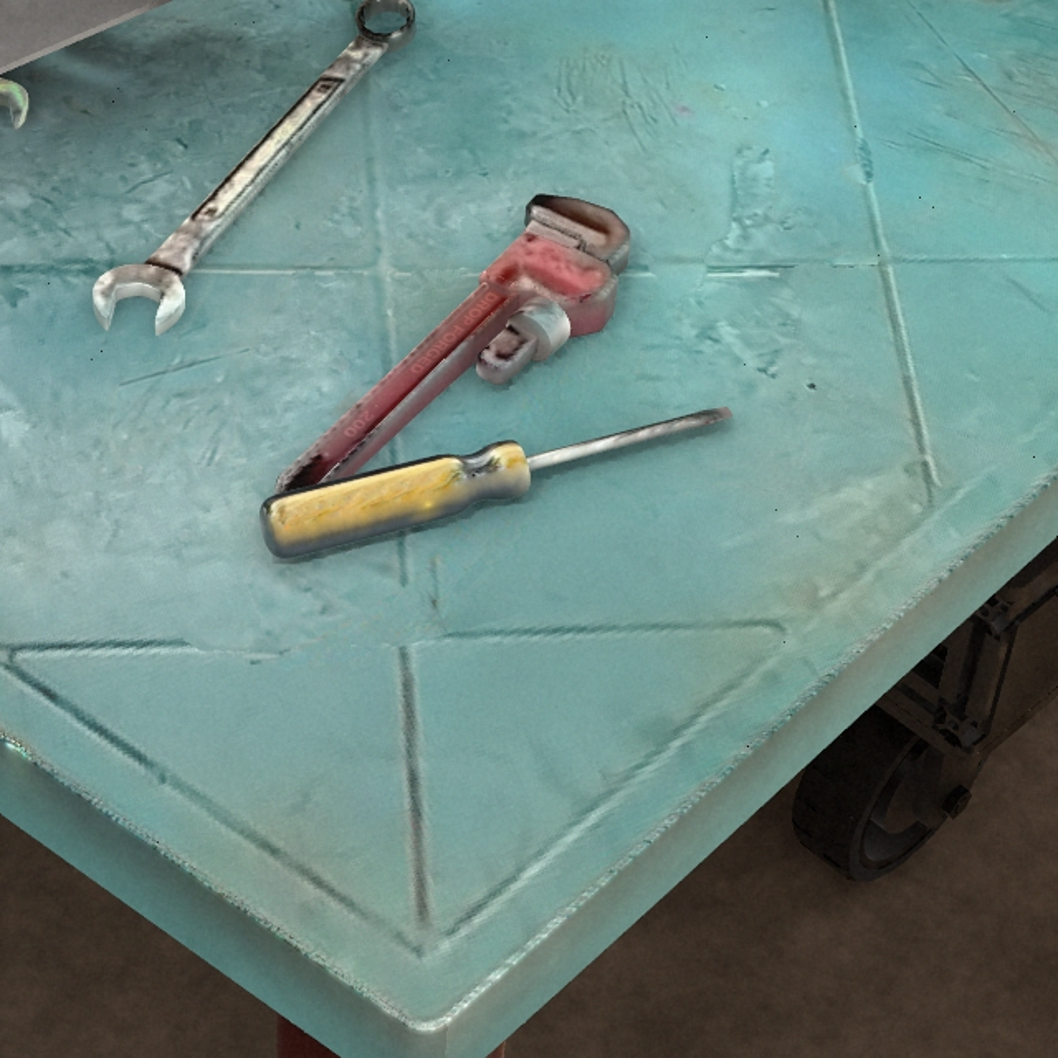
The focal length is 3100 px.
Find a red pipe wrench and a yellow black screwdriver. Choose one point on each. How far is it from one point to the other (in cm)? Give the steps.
Red pipe wrench: pixel (521, 295), depth ≈ 109.4 cm
Yellow black screwdriver: pixel (425, 491), depth ≈ 101.7 cm
Difference in the image plane ≈ 7.7 cm
Depth difference = 109.4 - 101.7 = 7.7 cm
Straight-line distance = √(difference in the image plane² + depth difference²) = √(7.7² + 7.7²) = 10.9 cm
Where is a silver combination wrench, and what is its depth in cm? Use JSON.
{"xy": [326, 91], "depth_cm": 118.0}
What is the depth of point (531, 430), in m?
1.07
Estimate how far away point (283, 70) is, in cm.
119.9
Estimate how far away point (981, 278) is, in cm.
114.1
